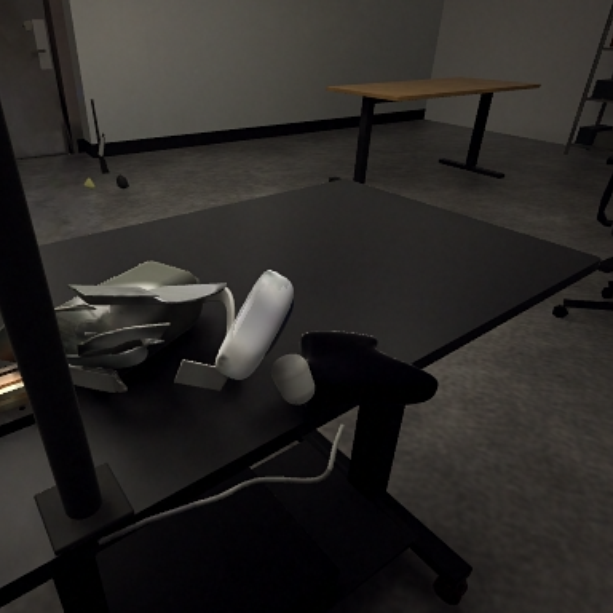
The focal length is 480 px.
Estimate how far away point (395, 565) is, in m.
1.154
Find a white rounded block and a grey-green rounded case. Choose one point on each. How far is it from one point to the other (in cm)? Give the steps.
White rounded block: pixel (249, 328), depth ≈ 39.9 cm
Grey-green rounded case: pixel (94, 337), depth ≈ 39.7 cm
Difference in the image plane ≈ 12.8 cm
Depth difference = 39.9 − 39.7 = 0.2 cm
Total distance = √(difference in the image plane² + depth difference²) = √(12.8² + 0.2²) = 12.8 cm
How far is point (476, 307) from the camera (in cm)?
63.0
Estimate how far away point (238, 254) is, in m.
0.781
